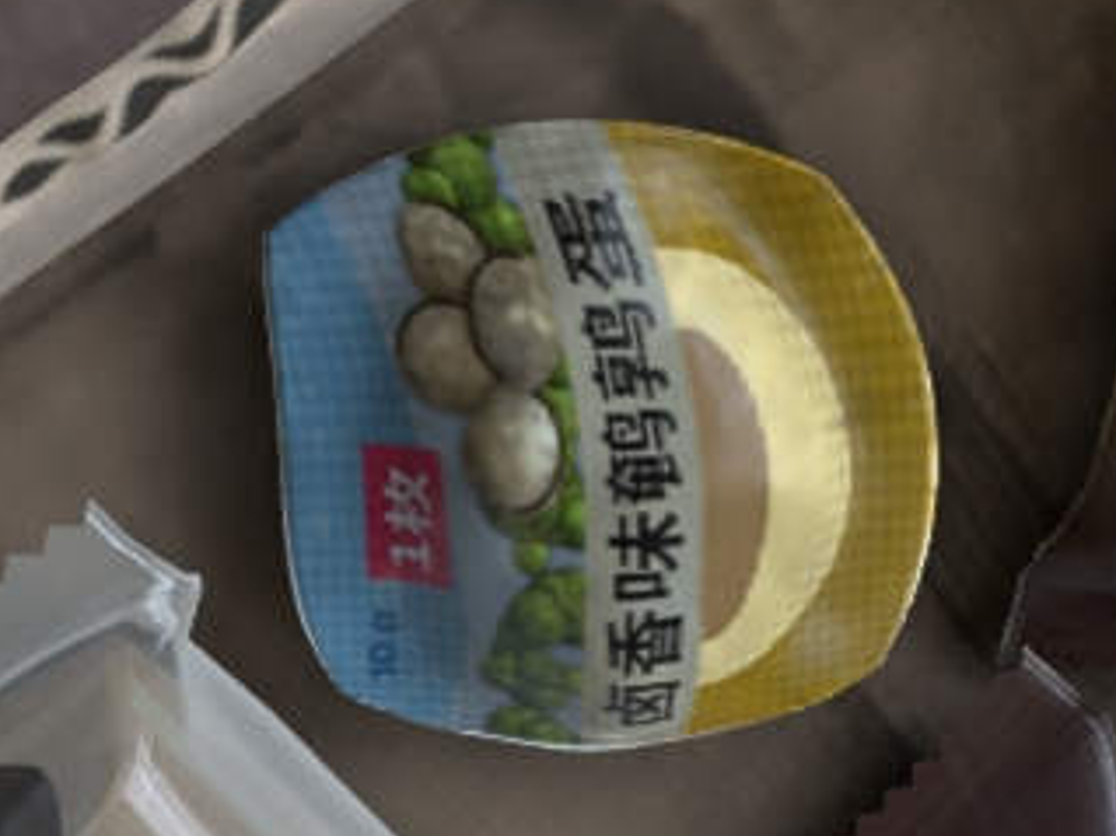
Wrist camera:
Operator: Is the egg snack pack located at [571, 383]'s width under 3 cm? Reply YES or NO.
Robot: NO
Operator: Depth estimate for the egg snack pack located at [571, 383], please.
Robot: approx. 15.8 cm
